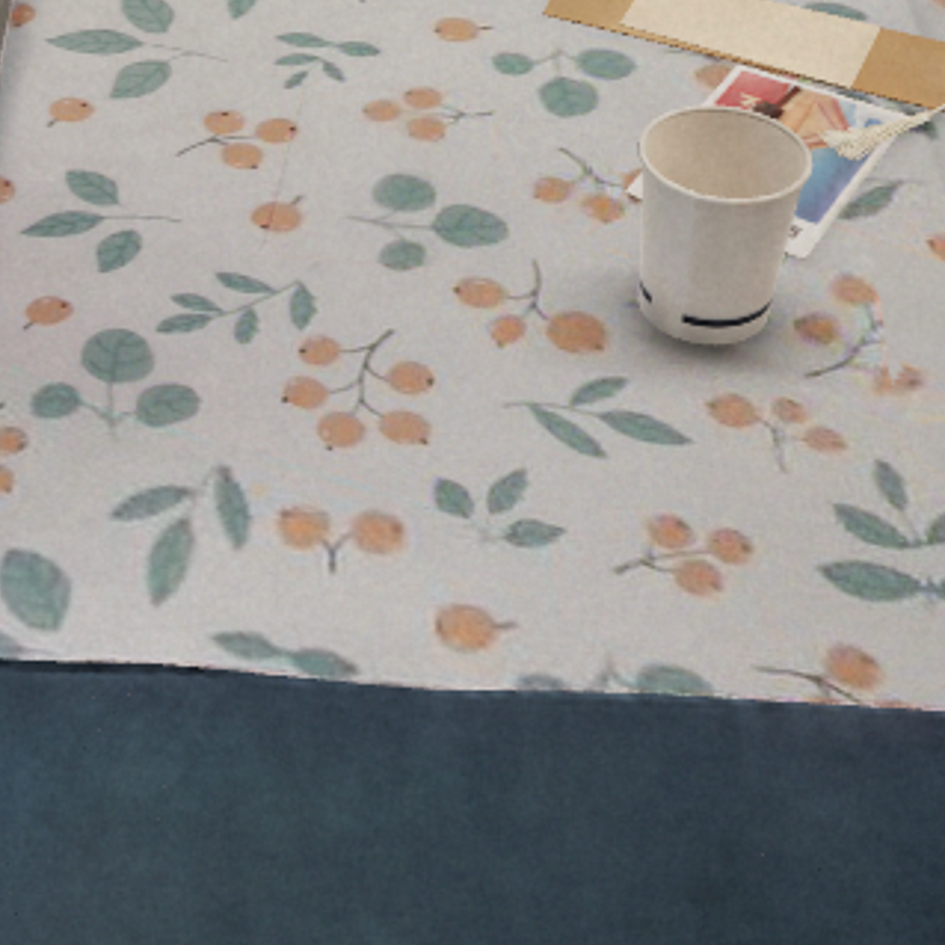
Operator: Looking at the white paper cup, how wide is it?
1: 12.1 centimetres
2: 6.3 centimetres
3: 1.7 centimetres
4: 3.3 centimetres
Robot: 2
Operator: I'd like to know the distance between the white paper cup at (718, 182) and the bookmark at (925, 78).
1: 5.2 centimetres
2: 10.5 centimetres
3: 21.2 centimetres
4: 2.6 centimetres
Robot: 3
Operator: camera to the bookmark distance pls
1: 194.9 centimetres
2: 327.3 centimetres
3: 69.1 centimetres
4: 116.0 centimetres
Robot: 4
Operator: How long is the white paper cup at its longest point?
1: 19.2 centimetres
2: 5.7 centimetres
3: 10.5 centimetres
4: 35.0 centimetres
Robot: 3
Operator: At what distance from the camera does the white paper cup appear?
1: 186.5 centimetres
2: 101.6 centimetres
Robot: 2
